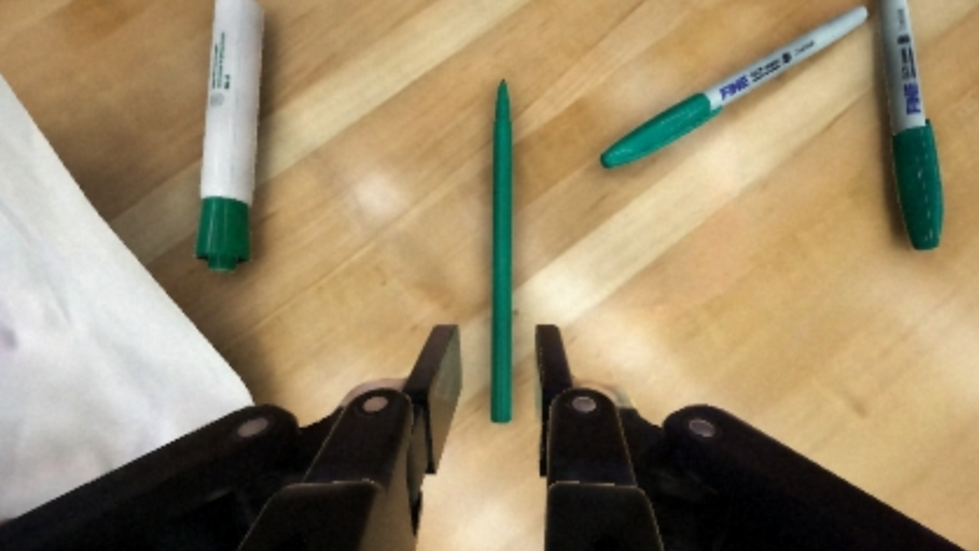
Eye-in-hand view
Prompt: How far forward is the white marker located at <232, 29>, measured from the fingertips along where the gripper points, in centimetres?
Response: 8.0 centimetres

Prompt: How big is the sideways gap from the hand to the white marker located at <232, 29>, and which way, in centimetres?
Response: left: 11.3 centimetres

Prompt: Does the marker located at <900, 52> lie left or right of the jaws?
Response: right

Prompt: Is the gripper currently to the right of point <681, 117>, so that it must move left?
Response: no

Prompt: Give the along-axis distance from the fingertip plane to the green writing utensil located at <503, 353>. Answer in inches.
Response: 1.2 inches

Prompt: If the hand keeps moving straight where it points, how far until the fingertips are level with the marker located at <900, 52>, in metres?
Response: 0.085 metres

